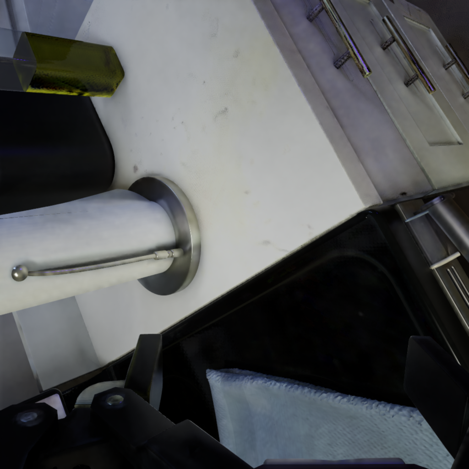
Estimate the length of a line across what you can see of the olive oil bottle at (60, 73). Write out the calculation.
Physical span ≈ 7.3 cm
Endpoints: (59, 94), (63, 38)
Span in the image = √((63 − 59)² + (94 − 38)²) = 56 px
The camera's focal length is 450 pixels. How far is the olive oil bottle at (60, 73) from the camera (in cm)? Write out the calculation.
Distance from the camera = focal length × physical span ÷ span in the image = 450 × 7.3 ÷ 56 = 58.7 cm
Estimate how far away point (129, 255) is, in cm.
54.7
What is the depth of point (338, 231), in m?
0.443
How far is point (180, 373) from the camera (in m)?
0.663
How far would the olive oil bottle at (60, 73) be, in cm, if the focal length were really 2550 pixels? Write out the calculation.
Distance from the camera = focal length × physical span ÷ span in the image = 2550 × 7.3 ÷ 56 = 332.4 cm
